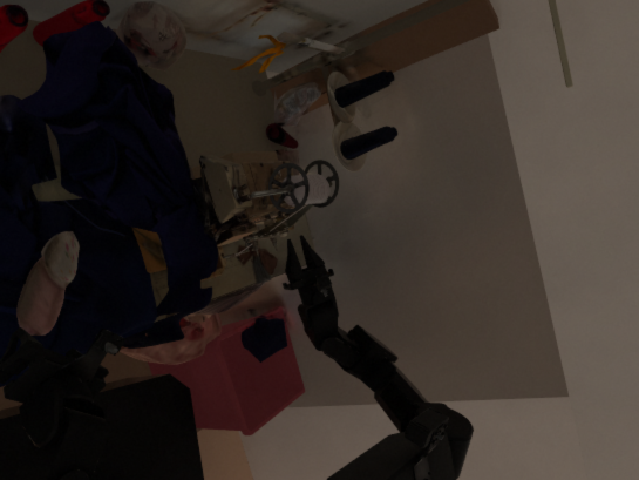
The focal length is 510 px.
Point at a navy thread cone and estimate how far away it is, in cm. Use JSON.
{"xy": [369, 140], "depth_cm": 117.3}
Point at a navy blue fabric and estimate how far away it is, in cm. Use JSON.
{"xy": [113, 123], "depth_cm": 85.0}
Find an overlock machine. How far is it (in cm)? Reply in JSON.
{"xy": [231, 194], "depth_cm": 91.8}
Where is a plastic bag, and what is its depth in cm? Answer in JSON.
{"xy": [149, 40], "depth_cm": 95.9}
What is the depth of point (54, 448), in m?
0.581
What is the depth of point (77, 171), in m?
0.837
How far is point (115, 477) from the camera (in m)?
1.323
